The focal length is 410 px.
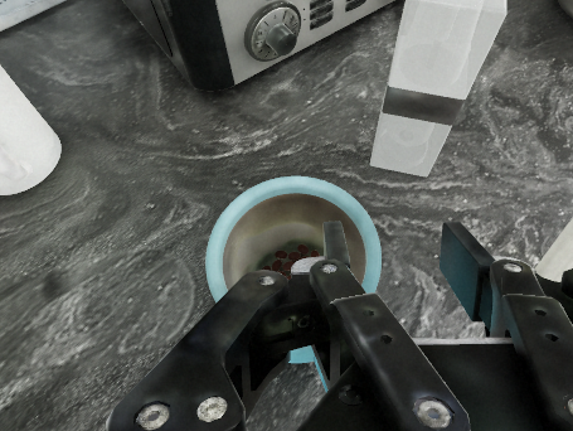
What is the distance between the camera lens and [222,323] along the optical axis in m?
0.10

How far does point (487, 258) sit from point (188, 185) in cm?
23.5

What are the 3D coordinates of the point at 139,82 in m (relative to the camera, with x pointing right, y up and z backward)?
(-0.130, 0.119, -0.364)

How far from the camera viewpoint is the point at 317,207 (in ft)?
0.76

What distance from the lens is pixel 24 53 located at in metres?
0.39

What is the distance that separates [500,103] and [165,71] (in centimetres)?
29.8

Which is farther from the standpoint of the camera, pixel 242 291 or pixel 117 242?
pixel 117 242

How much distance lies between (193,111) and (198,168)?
0.189ft

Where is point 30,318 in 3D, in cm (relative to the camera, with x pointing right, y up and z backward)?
(-16.2, -6.4, -28.3)

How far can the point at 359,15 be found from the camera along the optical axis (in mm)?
364

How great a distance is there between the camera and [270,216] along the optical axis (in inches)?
9.41

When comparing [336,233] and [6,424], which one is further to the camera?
[6,424]

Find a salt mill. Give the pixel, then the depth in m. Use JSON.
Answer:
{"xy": [442, 27], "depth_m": 0.187}

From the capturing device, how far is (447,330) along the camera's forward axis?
0.861ft

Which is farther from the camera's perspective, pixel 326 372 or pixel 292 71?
pixel 292 71

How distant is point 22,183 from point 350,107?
0.847 feet

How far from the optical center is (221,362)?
0.295 feet

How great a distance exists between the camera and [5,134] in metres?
0.28
